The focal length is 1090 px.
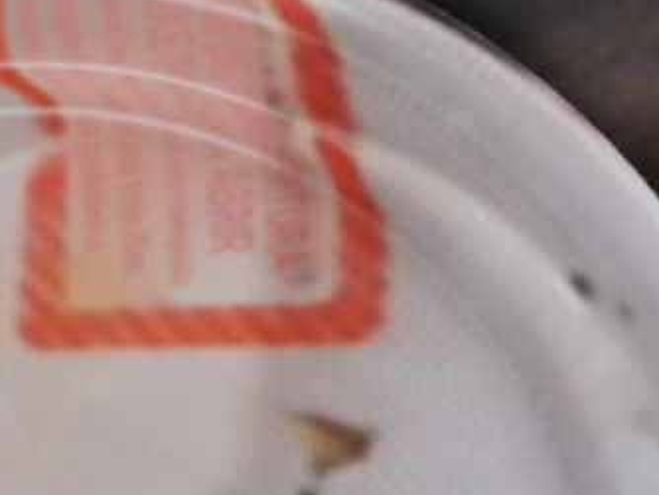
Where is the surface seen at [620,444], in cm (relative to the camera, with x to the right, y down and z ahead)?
(3.3, 2.3, 12.5)

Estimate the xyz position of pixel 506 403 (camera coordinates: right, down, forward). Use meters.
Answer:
(0.021, 0.019, 0.130)

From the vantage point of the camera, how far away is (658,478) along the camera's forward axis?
0.410ft

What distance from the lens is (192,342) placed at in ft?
0.42

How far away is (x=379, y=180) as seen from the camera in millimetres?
127

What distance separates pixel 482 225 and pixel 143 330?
0.136ft

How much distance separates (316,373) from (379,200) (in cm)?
2.2

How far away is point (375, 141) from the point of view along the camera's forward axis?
0.13 metres

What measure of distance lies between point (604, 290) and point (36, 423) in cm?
6.8

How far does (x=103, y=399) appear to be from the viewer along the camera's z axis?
0.13m

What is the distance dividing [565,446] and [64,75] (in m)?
0.07

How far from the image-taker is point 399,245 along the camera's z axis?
130mm

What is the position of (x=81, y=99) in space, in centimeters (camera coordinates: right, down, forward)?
(-2.9, -1.8, 12.9)

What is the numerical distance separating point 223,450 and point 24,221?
36 millimetres

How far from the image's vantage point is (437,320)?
130mm

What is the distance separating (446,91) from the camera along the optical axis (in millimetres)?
126

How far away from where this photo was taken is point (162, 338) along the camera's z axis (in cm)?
12.8

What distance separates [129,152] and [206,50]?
0.050ft
